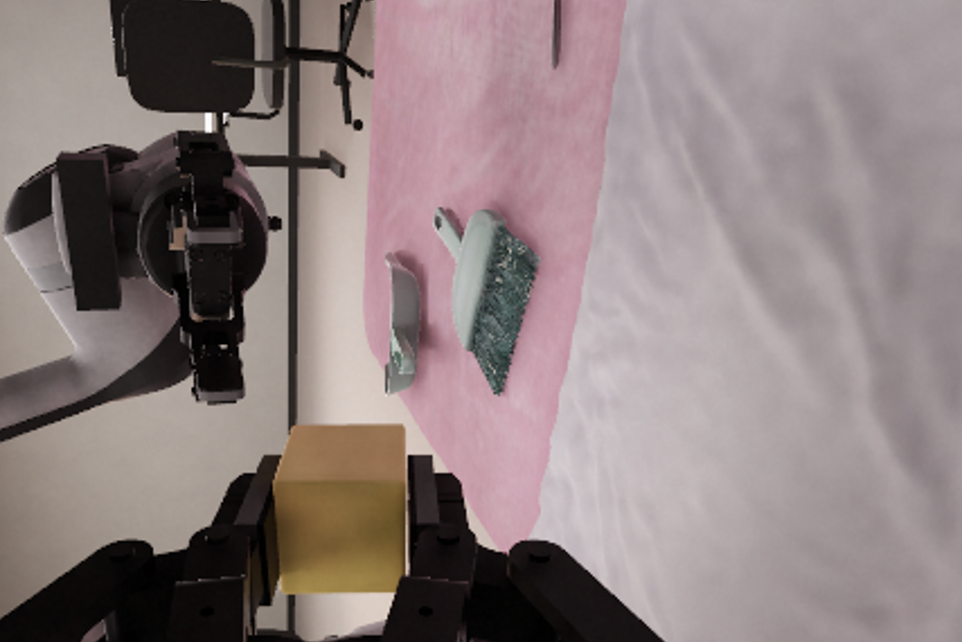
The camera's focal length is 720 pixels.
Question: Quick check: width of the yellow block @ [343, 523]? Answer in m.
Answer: ~0.031 m

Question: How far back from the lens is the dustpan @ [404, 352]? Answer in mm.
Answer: ~677 mm

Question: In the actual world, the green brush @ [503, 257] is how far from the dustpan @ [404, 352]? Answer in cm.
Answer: ~16.4 cm

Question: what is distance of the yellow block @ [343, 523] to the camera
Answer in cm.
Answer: ~17.0 cm

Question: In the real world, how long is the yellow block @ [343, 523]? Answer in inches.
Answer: ~1.7 in

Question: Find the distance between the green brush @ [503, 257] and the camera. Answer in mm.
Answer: ~544 mm

